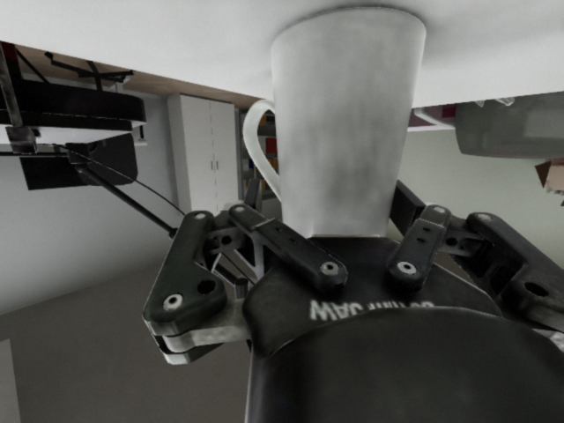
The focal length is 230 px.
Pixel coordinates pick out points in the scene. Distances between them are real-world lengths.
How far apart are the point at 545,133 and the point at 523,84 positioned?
1.126m

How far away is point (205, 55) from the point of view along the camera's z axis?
0.145 metres

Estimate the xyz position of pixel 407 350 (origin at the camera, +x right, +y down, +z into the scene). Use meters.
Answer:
(0.020, 0.022, 0.036)

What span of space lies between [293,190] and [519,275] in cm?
9.9

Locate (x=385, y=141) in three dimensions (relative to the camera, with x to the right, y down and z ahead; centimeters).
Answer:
(5.2, -3.5, 11.5)

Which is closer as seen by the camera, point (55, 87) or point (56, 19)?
point (56, 19)

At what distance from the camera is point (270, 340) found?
2.42 inches

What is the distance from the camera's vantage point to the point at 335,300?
72mm

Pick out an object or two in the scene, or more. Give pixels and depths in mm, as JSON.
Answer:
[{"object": "white cup", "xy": [339, 148], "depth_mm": 113}]

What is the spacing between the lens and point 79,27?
0.112 m

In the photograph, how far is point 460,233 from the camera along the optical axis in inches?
4.37

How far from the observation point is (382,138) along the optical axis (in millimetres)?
114

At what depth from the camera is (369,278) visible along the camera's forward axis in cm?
7.9

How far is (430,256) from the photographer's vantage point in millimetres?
80

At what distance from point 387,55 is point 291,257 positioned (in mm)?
98

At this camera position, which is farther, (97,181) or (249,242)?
(97,181)

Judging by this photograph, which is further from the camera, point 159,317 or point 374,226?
point 374,226
